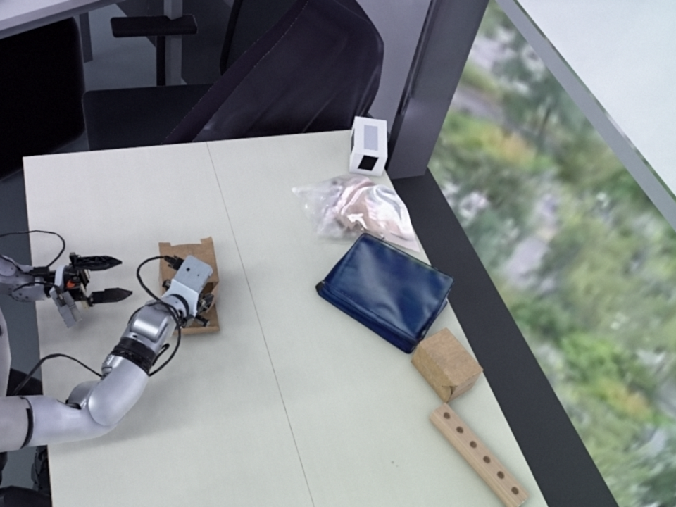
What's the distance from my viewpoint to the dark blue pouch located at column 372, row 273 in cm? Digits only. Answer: 145
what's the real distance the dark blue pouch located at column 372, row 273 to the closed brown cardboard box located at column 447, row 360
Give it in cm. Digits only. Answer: 23
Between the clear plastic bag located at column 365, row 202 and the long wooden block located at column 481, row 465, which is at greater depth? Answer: clear plastic bag
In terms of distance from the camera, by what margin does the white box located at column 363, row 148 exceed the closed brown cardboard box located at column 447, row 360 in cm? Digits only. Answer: 33
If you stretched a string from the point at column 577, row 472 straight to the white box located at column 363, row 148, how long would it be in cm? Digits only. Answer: 88
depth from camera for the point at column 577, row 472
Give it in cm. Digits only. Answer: 172
